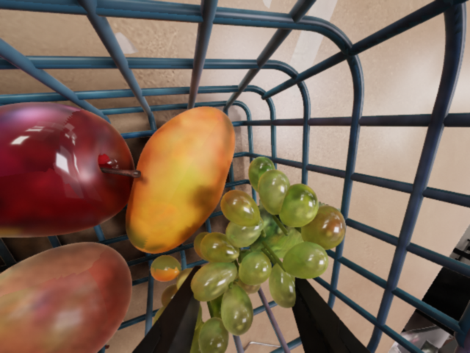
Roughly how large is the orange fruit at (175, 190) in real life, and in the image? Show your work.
Real size ≈ 9.7 cm
Opposite edges: (158, 252), (200, 106)
Apparent size = √((200 - 158)² + (252 - 106)²) = 152 px
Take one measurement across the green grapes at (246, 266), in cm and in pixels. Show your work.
Real size ≈ 6.9 cm
Opposite edges: (199, 234), (295, 300)
Apparent size = √((295 - 199)² + (300 - 234)²) = 116 px
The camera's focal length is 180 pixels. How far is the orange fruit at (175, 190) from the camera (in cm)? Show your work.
Distance from the camera = focal length × real size / apparent size = 180 × 9.7 / 152 = 11.5 cm
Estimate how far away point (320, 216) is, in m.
0.09
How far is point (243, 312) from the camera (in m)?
0.09
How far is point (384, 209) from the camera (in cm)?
28.5
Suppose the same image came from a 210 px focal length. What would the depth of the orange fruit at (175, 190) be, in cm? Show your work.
Distance from the camera = focal length × real size / apparent size = 210 × 9.7 / 152 = 13.4 cm
